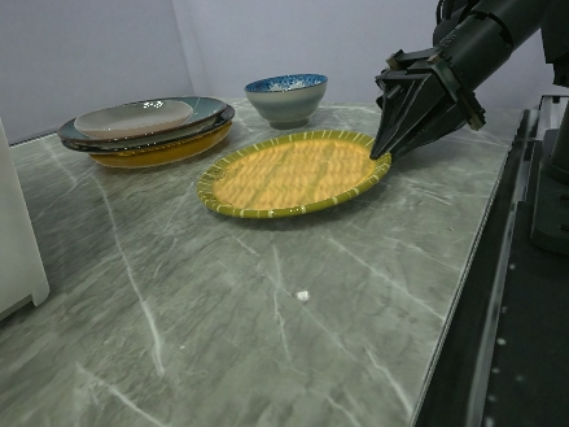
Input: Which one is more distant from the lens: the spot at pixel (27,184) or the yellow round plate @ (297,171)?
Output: The spot at pixel (27,184).
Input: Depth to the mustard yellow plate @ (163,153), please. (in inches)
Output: ~15 inches.
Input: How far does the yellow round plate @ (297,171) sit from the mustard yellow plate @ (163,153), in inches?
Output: ~7 inches.
